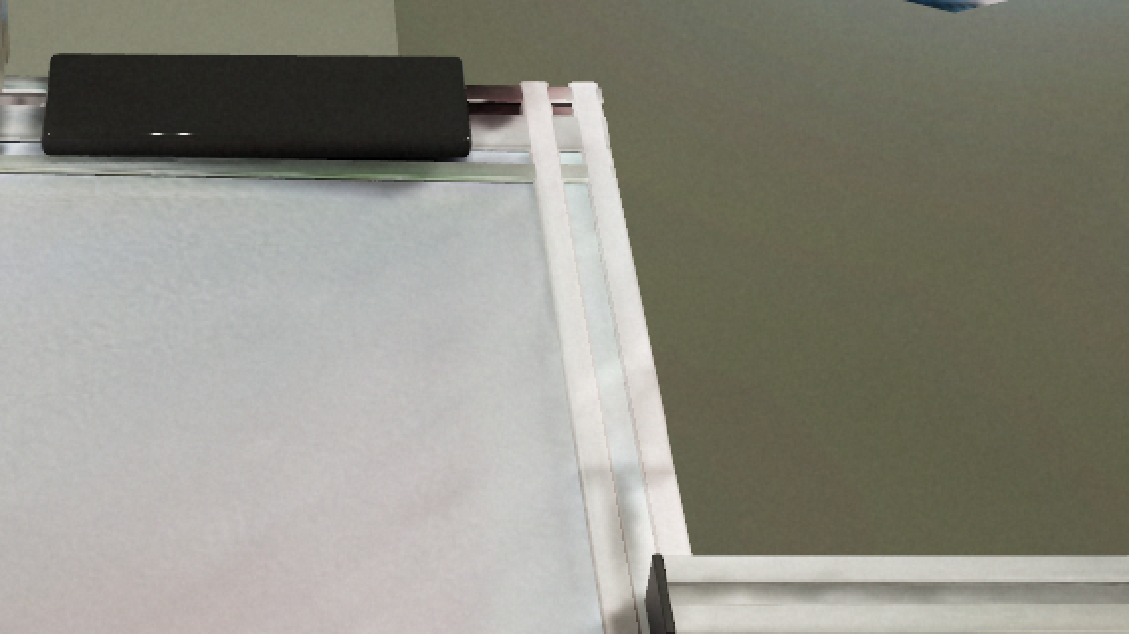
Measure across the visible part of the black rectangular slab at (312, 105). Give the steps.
Physical span: about 15.1 cm
Edges: (43, 104), (467, 106)
Span in the image = sqrt((467 - 43)^2 + (106 - 104)^2) = 424 px
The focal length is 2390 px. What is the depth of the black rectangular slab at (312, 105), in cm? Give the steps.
Distance = focal length * physical span / span in the image = 2390 * 15.1 / 424 = 85.1 cm
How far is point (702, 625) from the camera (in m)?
0.65
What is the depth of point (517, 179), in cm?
84.1
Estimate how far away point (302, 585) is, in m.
0.68
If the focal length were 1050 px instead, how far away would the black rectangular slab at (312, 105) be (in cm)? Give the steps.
Distance = focal length * physical span / span in the image = 1050 * 15.1 / 424 = 37.4 cm
